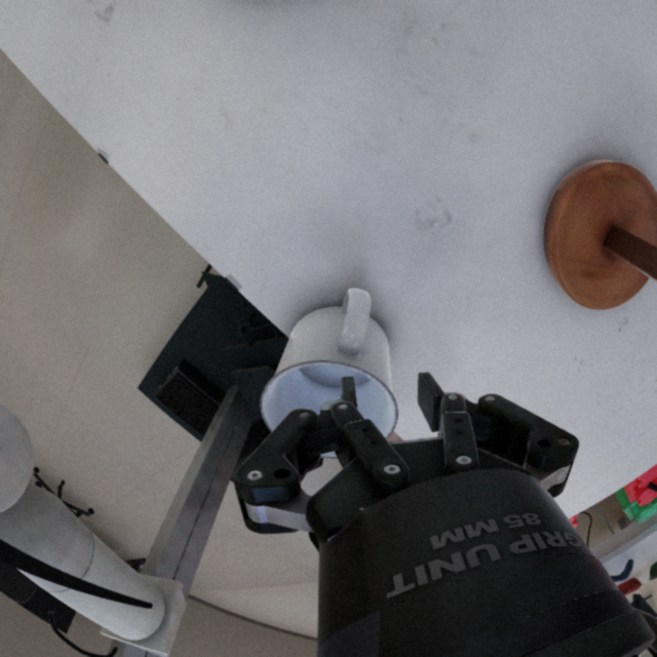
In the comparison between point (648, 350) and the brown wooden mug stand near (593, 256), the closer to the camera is the brown wooden mug stand near (593, 256).
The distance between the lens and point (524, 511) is 5.6 cm.
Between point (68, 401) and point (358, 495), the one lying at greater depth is point (68, 401).
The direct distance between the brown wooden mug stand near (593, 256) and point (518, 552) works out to 30.2 cm.
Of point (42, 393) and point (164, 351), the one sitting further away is point (42, 393).
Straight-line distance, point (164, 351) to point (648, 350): 112.8 cm.
